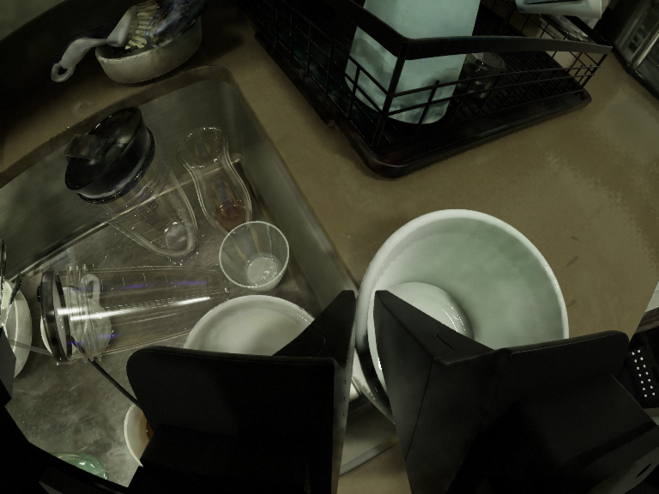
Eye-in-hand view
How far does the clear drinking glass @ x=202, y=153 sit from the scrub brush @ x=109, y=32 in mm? 194 mm
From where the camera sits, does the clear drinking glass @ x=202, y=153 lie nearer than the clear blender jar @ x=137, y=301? No
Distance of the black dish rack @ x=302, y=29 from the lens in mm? 327 mm
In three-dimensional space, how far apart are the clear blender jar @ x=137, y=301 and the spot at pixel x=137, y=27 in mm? 304 mm
